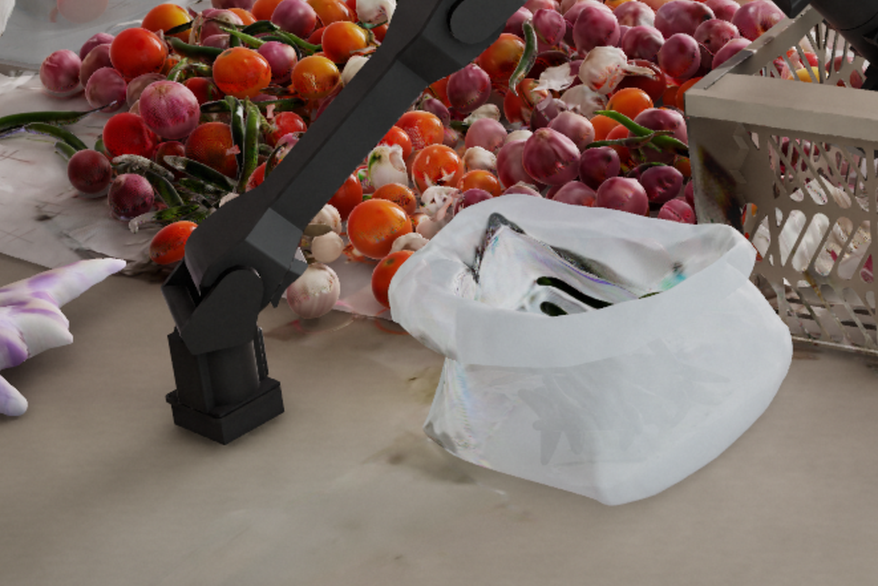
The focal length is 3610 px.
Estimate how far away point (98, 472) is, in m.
2.70
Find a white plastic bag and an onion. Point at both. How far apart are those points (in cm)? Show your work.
White plastic bag: at (692, 370), depth ≈ 259.7 cm
Onion: at (166, 113), depth ≈ 312.9 cm
Offset across the image ≈ 48.1 cm
Depth offset = 312.9 - 259.7 = 53.2 cm
Straight-line distance = √(offset across the image² + depth offset²) = √(48.1² + 53.2²) = 71.7 cm
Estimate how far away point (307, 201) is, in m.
2.67
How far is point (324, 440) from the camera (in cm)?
270.3
